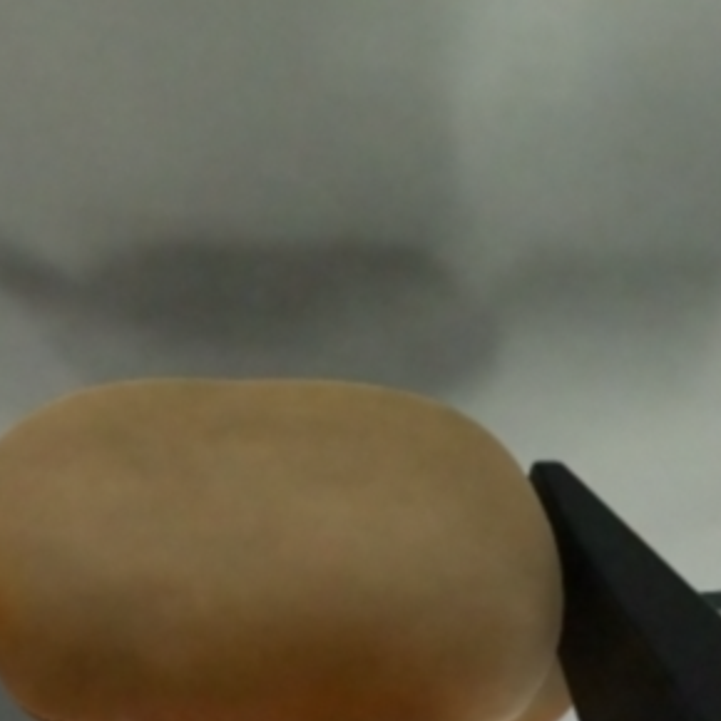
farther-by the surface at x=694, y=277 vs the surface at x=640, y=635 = 2.3 inches
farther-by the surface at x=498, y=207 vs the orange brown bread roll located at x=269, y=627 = 1.5 inches
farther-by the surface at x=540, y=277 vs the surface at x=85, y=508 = 2.3 inches
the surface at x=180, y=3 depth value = 3.1 inches
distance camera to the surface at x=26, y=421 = 3.3 inches
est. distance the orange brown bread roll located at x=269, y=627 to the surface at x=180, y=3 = 2.8 inches
